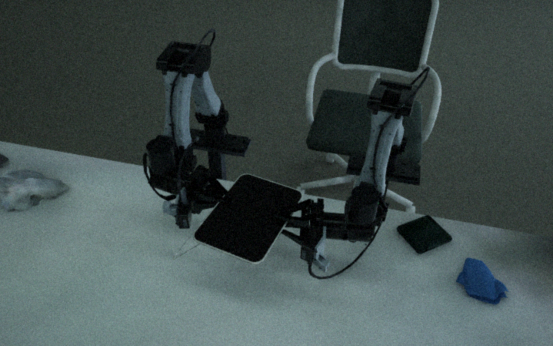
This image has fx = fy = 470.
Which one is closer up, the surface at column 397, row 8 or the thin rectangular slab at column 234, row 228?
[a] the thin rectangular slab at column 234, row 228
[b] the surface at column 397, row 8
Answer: a
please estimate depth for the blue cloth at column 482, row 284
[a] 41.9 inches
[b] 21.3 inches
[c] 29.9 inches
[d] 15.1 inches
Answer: a
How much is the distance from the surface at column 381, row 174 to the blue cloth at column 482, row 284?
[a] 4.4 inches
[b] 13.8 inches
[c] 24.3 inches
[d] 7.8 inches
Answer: b
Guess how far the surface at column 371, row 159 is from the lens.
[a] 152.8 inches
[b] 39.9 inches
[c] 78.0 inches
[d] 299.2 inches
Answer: b
